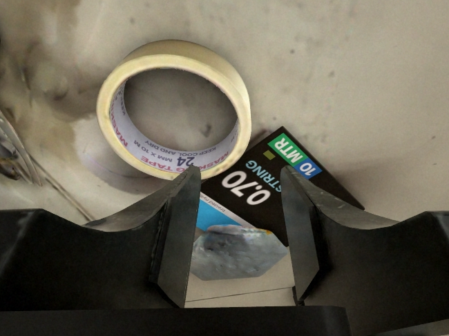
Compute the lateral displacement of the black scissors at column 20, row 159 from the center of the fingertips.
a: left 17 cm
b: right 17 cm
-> a: left 17 cm
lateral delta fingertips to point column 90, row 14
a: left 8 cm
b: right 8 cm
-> a: left 8 cm
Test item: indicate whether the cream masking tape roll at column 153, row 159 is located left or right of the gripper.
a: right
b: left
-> b: left
